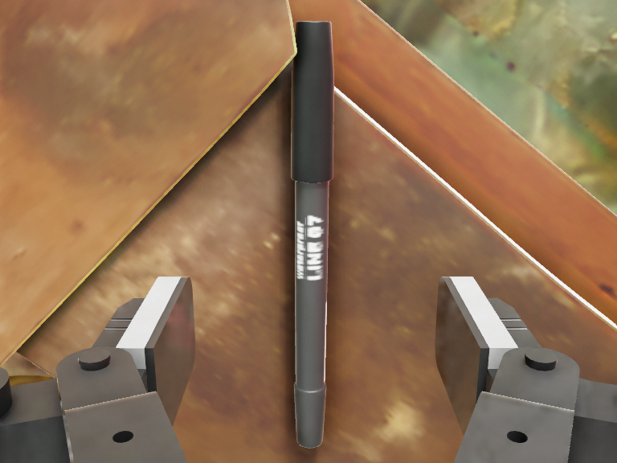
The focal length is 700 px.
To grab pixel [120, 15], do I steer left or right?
Left
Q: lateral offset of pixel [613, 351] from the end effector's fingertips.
10.4 cm right
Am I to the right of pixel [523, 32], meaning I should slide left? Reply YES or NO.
NO
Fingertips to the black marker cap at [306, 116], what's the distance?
About 7.3 cm
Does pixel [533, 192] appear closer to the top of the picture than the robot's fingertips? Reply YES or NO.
YES
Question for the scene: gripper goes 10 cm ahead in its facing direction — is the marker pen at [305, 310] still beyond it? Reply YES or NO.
NO
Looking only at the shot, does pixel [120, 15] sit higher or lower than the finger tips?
Higher
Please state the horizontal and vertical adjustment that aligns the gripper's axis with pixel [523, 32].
8.7 cm right, 5.7 cm up
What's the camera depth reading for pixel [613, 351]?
About 24.2 cm
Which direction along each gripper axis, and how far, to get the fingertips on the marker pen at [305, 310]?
0.3 cm left, 2.6 cm down, 6.4 cm forward
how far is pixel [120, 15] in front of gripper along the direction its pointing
About 6.4 cm
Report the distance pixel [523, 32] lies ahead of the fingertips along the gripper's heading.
About 15.7 cm
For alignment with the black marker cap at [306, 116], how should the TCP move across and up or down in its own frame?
0.2 cm left, 3.6 cm up
